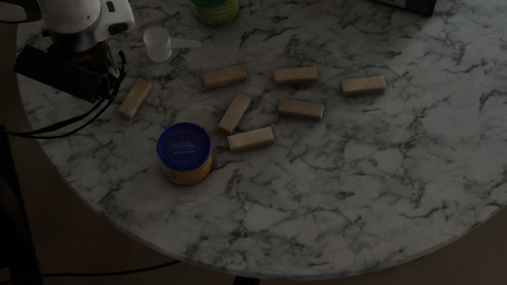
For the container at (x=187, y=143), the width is 0.09 m.
